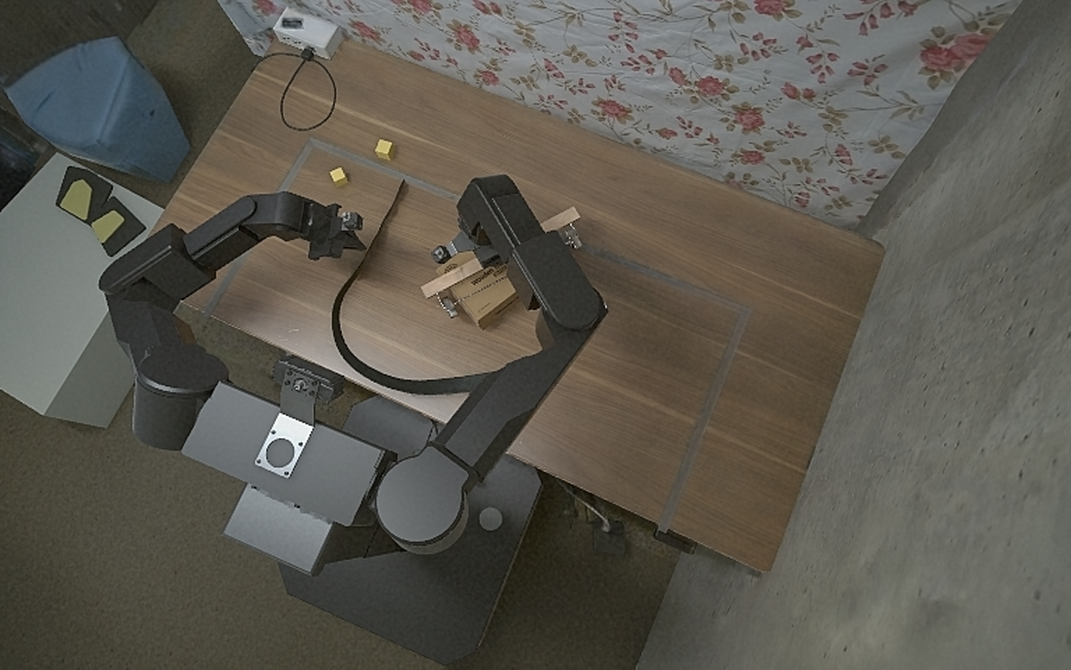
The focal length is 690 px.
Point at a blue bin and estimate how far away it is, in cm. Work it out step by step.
Pixel: (106, 109)
Endpoints: (61, 149), (153, 74)
Size in the image = sqrt((153 - 61)^2 + (149 - 74)^2) = 119 px
Actual size ≈ 37.9 cm
Distance = focal length * actual size / size in the image = 690 * 37.9 / 119 = 219.8 cm
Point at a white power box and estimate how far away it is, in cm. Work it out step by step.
Pixel: (294, 31)
Endpoints: (277, 21), (340, 44)
Size in the image = sqrt((340 - 277)^2 + (44 - 21)^2) = 67 px
Actual size ≈ 14.8 cm
Distance = focal length * actual size / size in the image = 690 * 14.8 / 67 = 152.4 cm
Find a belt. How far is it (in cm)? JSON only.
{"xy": [340, 344], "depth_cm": 143.6}
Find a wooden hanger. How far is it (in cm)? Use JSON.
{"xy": [427, 289], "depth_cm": 139.5}
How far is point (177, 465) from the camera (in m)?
2.265
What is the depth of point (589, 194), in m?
1.521
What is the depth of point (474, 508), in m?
1.962
